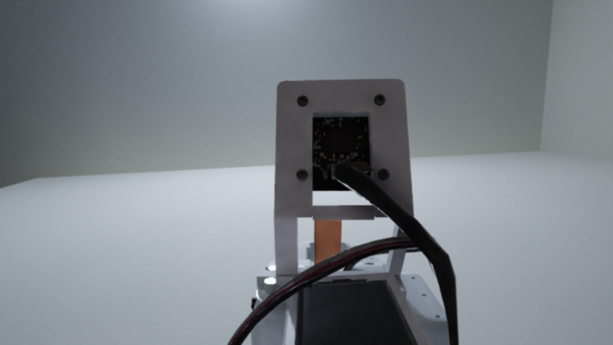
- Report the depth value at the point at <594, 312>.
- 48.6 centimeters
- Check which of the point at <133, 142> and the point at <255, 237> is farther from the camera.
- The point at <133, 142>
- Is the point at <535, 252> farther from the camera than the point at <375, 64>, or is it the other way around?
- The point at <375, 64>
